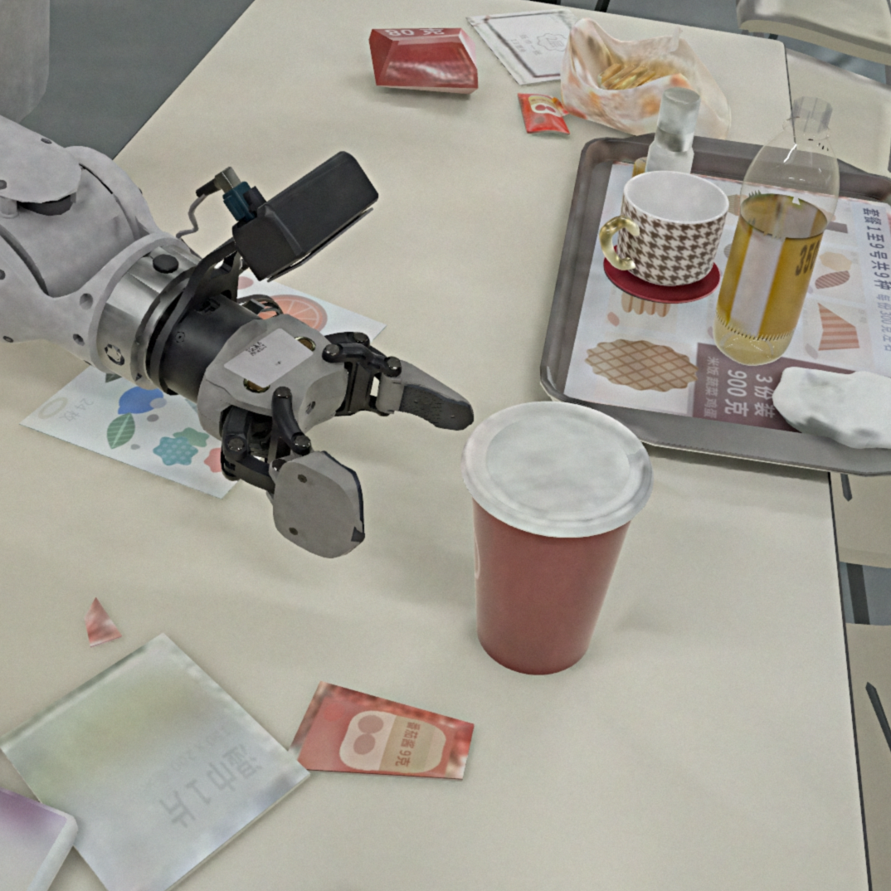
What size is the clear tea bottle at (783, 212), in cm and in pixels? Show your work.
Actual span ≈ 18.0 cm
Edges: (734, 360), (821, 99)
Span in the image = √((821 − 734)² + (360 − 99)²) = 275 px
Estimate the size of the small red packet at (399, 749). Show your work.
Actual span ≈ 8.4 cm
Edges: (301, 722), (465, 768)
Span in the image = √((465 − 301)² + (768 − 722)²) = 170 px
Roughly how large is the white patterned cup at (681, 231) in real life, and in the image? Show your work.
Actual span ≈ 7.7 cm
Edges: (620, 213), (719, 243)
Span in the image = √((719 − 620)² + (243 − 213)²) = 103 px
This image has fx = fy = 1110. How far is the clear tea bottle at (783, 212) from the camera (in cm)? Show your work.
Depth = focal length × actual span / span in the image = 1110 × 18.0 / 275 = 72.7 cm
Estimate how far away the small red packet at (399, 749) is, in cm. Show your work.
Depth = focal length × actual span / span in the image = 1110 × 8.4 / 170 = 54.8 cm
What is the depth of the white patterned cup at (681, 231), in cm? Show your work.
Depth = focal length × actual span / span in the image = 1110 × 7.7 / 103 = 83.0 cm
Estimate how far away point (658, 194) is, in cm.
87.0
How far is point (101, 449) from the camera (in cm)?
67.5
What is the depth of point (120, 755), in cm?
51.6
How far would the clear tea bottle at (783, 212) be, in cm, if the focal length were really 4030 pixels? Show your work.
Depth = focal length × actual span / span in the image = 4030 × 18.0 / 275 = 263.8 cm
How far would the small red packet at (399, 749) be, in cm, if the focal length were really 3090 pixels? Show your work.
Depth = focal length × actual span / span in the image = 3090 × 8.4 / 170 = 152.7 cm
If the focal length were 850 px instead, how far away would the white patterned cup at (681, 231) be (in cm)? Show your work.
Depth = focal length × actual span / span in the image = 850 × 7.7 / 103 = 63.5 cm
